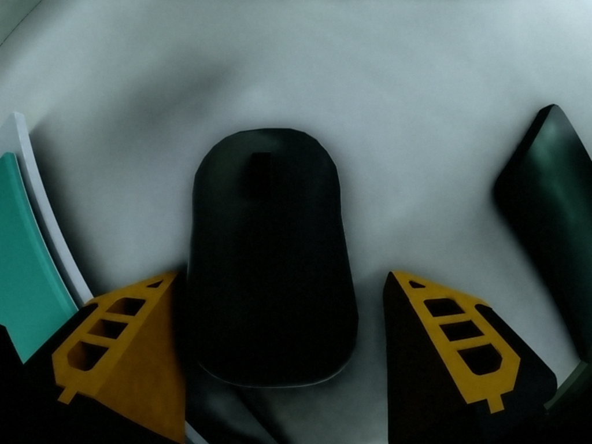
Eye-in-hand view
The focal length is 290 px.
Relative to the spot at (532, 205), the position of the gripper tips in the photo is lower.
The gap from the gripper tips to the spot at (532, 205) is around 12 cm.
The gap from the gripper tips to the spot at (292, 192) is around 3 cm.
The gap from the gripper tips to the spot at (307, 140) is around 5 cm.
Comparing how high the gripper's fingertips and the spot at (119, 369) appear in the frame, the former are higher.
